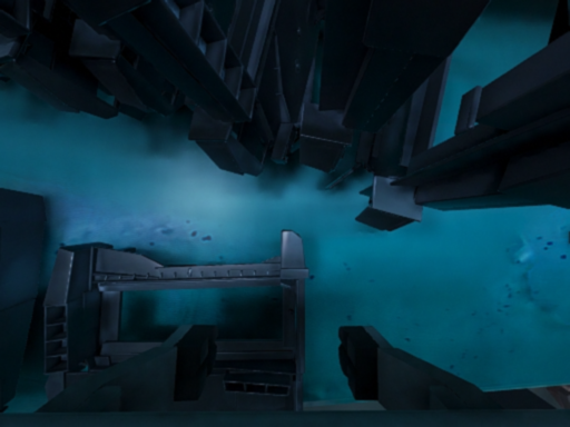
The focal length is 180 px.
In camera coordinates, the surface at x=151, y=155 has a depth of seven inches.
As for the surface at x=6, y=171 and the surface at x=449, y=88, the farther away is the surface at x=449, y=88.
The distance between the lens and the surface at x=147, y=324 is seven inches.
